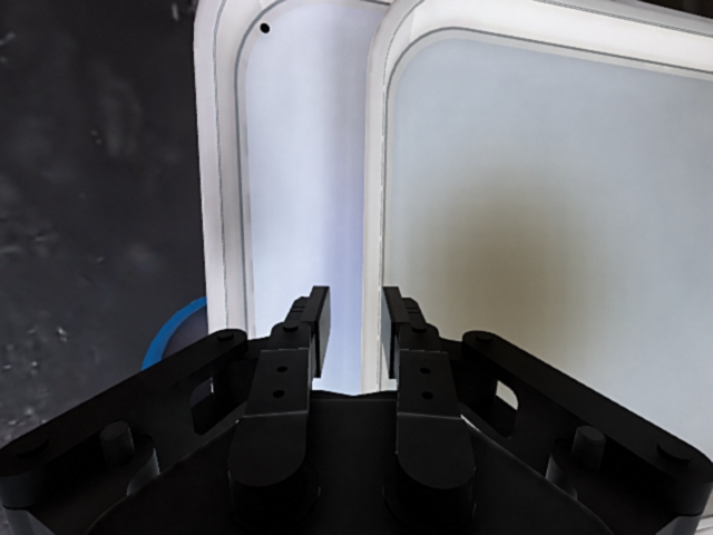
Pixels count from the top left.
Tell me the depth offset from point 370,477 to point 508,30.

15.9 cm

What depth does the camera see point 323,239 at?

20.8 cm

Estimate how far from the lens point 641,414 is.

27.1 cm

What is the distance between the camera and point 583,265?

25.1 cm

Point 641,414 to point 508,30, how far?

28.5 cm

please estimate depth for point 302,6

19.6 cm

